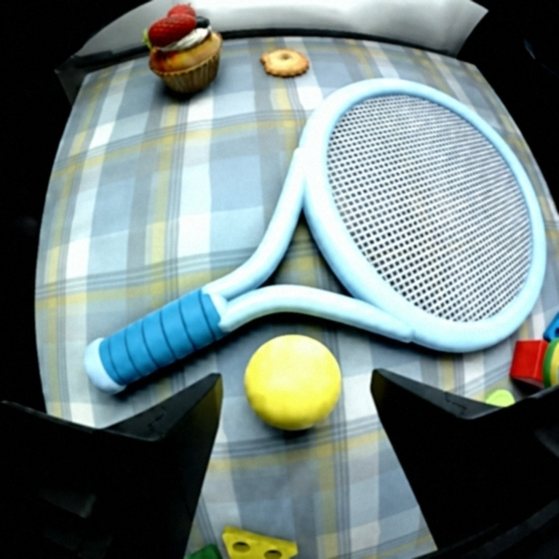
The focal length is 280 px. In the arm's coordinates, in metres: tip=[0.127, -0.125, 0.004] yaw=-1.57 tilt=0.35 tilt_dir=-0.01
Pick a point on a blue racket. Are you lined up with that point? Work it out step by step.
Blue racket: pixel (118, 357)
Spot straight below the gripper: (297, 383)
Gap right in the image ~ -0.091 m
Gap up in the image ~ 0.006 m
Image right, in the arm's axes = (cos(yaw), sin(yaw)) = (cos(-1.57), sin(-1.57)) = (0.001, -1.000)
Image up, in the arm's axes = (-sin(yaw), cos(yaw)) = (1.000, 0.001)
Move = gap right * image right + gap up * image up = -0.091 * (0.001, -1.000) + 0.006 * (1.000, 0.001) = (0.006, 0.091) m
New position = tip + move = (0.127, -0.125) + (0.006, 0.091) = (0.133, -0.034) m
Length of the move = sqrt(0.006**2 + 0.091**2) = 0.091 m
Lined up (within 0.02 m)? 0.091 >= 0.02, so no
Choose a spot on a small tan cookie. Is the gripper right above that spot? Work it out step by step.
Small tan cookie: pixel (291, 65)
Spot straight below the gripper: (297, 383)
Gap right in the image ~ 0.006 m (measured parallel to the ground, though from here the point appears left of the landing spot)
Gap up in the image ~ 0.242 m
Image right, in the arm's axes = (cos(yaw), sin(yaw)) = (cos(-1.57), sin(-1.57)) = (0.001, -1.000)
Image up, in the arm's axes = (-sin(yaw), cos(yaw)) = (1.000, 0.001)
Move = gap right * image right + gap up * image up = 0.006 * (0.001, -1.000) + 0.242 * (1.000, 0.001) = (0.242, -0.006) m
New position = tip + move = (0.127, -0.125) + (0.242, -0.006) = (0.369, -0.131) m
Length of the move = sqrt(0.242**2 + (-0.006)**2) = 0.242 m
Lined up (within 0.02 m)? 0.242 >= 0.02, so no
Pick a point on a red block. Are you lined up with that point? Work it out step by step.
Red block: pixel (530, 350)
Spot straight below the gripper: (297, 383)
Gap right in the image ~ 0.180 m
Gap up in the image ~ -0.003 m
Image right, in the arm's axes = (cos(yaw), sin(yaw)) = (cos(-1.57), sin(-1.57)) = (0.001, -1.000)
Image up, in the arm's axes = (-sin(yaw), cos(yaw)) = (1.000, 0.001)
Move = gap right * image right + gap up * image up = 0.180 * (0.001, -1.000) + (-0.003) * (1.000, 0.001) = (-0.003, -0.180) m
New position = tip + move = (0.127, -0.125) + (-0.003, -0.180) = (0.124, -0.305) m
Length of the move = sqrt((-0.003)**2 + (-0.180)**2) = 0.180 m
Lined up (within 0.02 m)? 0.180 >= 0.02, so no
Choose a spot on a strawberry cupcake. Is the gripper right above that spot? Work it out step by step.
Strawberry cupcake: pixel (183, 31)
Spot straight below the gripper: (297, 383)
Gap right in the image ~ -0.076 m
Gap up in the image ~ 0.222 m
Image right, in the arm's axes = (cos(yaw), sin(yaw)) = (cos(-1.57), sin(-1.57)) = (0.001, -1.000)
Image up, in the arm's axes = (-sin(yaw), cos(yaw)) = (1.000, 0.001)
Move = gap right * image right + gap up * image up = -0.076 * (0.001, -1.000) + 0.222 * (1.000, 0.001) = (0.222, 0.076) m
New position = tip + move = (0.127, -0.125) + (0.222, 0.076) = (0.349, -0.049) m
Length of the move = sqrt(0.222**2 + 0.076**2) = 0.235 m
Lined up (within 0.02 m)? 0.235 >= 0.02, so no
